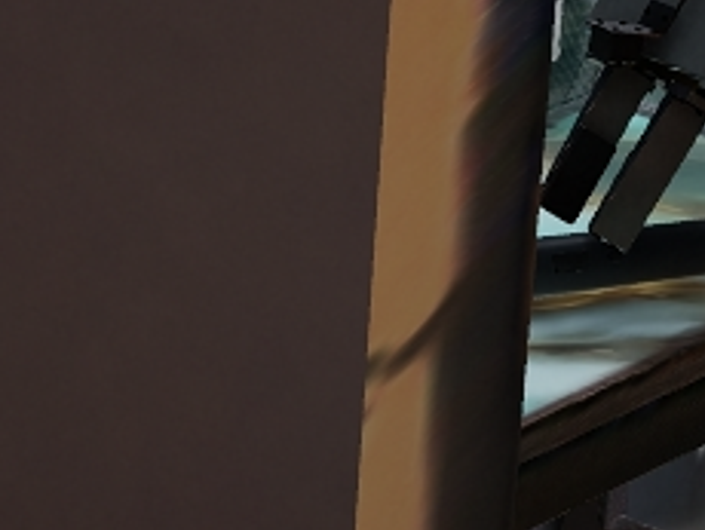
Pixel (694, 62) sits 2.68 m from the camera.
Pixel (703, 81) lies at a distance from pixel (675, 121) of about 0.03 m.
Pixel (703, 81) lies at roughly 2.68 m from the camera.
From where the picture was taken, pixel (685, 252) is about 2.76 m away.
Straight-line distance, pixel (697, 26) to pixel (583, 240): 0.14 m.
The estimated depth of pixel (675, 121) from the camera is 2.70 m.
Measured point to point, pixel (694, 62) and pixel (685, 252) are 0.13 m apart.
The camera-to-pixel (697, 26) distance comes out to 2.69 m.
